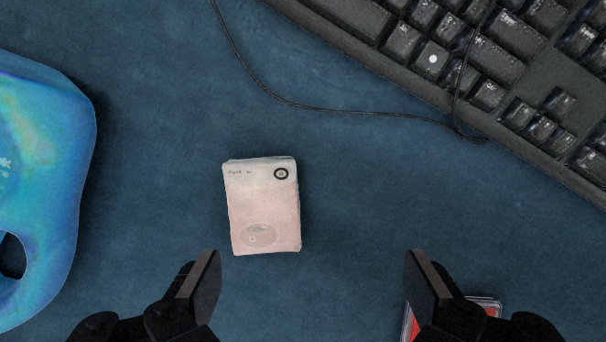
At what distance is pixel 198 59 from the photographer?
9.77 inches

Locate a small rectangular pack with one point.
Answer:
(259, 200)

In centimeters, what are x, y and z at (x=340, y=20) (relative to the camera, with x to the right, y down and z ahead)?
(2.4, -9.7, 22.1)

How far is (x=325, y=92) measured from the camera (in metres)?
0.253

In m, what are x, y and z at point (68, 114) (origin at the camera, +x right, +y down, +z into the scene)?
(-0.148, -0.036, 0.218)

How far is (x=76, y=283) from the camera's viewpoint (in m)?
0.305

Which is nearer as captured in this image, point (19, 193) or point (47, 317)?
point (19, 193)

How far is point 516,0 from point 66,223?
1.108ft

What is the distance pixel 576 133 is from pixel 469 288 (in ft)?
0.493

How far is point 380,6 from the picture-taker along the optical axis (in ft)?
0.715

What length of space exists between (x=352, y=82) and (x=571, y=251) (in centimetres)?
23.7

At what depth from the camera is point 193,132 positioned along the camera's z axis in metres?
0.263

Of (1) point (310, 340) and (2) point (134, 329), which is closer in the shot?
(2) point (134, 329)

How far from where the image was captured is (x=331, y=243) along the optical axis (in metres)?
0.288

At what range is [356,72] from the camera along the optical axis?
0.248 meters

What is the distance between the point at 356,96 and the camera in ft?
0.831

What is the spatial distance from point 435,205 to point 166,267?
236 millimetres

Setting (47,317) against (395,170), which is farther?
(47,317)
